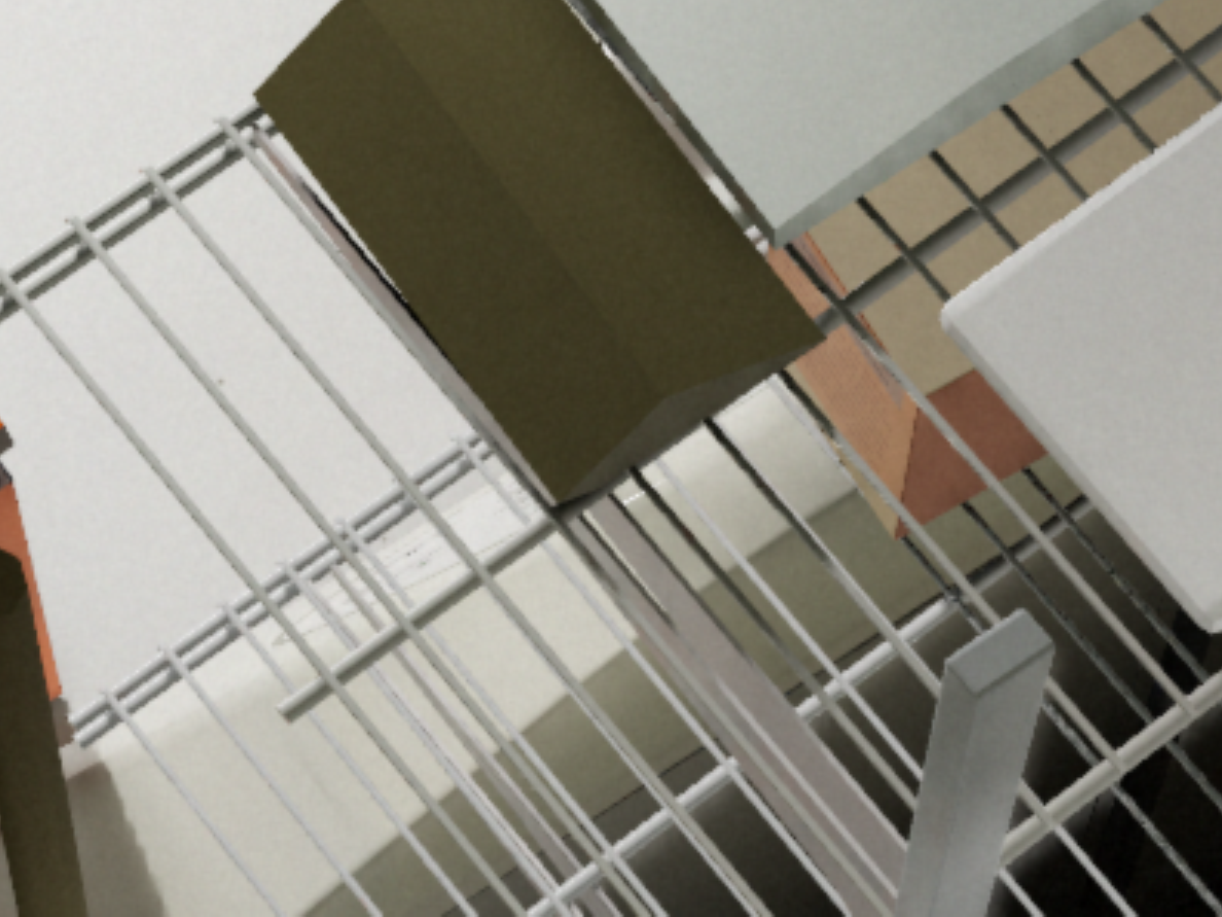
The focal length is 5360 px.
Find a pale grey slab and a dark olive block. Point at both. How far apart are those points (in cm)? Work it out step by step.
Pale grey slab: pixel (779, 60), depth ≈ 150.4 cm
Dark olive block: pixel (671, 310), depth ≈ 146.8 cm
Difference in the image plane ≈ 7.5 cm
Depth difference = 150.4 − 146.8 = 3.6 cm
Straight-line distance = √(difference in the image plane² + depth difference²) = √(7.5² + 3.6²) = 8.3 cm
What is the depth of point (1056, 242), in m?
1.495
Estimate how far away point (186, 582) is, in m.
2.182
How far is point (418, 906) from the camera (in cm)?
211.8
